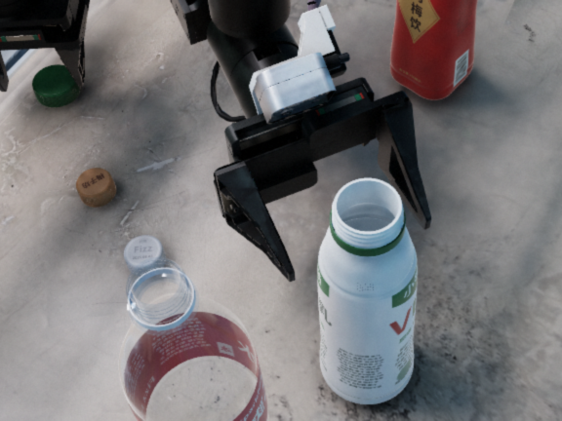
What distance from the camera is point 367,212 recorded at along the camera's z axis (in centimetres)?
50.5

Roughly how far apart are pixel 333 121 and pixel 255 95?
5.4cm

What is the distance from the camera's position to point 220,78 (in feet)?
2.568

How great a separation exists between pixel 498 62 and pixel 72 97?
1.225 ft

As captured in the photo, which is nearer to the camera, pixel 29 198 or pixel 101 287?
pixel 101 287

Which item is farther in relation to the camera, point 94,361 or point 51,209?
point 51,209

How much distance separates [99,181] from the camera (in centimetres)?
70.9

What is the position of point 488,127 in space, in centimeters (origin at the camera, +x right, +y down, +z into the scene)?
(17.1, -6.9, 72.9)

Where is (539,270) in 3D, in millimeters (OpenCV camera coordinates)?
(190, 44, 650)

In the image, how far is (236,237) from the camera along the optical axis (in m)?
0.687

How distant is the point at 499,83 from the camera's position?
2.476ft

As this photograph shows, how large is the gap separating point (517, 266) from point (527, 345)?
0.064 meters

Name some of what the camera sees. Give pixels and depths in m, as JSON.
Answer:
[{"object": "white bottle", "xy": [367, 255], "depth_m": 0.457}, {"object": "green bottle cap", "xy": [56, 80], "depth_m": 0.775}, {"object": "orange bottle cap", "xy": [96, 179], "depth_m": 0.710}, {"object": "red bottle", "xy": [429, 27], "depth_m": 0.680}, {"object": "clear bottle", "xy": [207, 381], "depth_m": 0.410}]

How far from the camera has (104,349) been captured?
0.641 metres

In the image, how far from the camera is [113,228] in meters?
0.701

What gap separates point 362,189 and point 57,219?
1.079 ft

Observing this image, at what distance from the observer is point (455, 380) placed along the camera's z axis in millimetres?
607

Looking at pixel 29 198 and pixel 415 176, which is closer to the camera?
pixel 415 176
